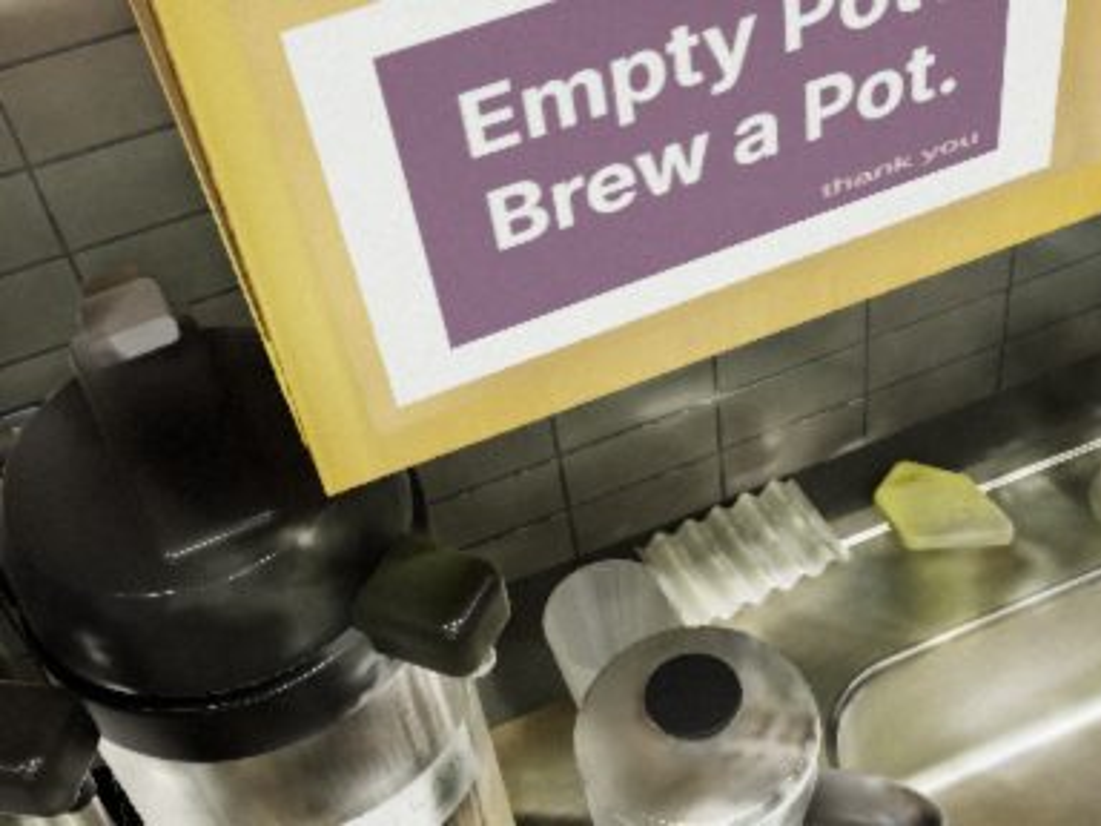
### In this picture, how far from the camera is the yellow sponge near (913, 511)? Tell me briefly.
Relative to the camera, the yellow sponge near (913, 511) sits at a depth of 102.4 cm.

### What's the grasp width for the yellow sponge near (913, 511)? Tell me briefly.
A gripper closing on the yellow sponge near (913, 511) needs an opening of about 7.2 cm.

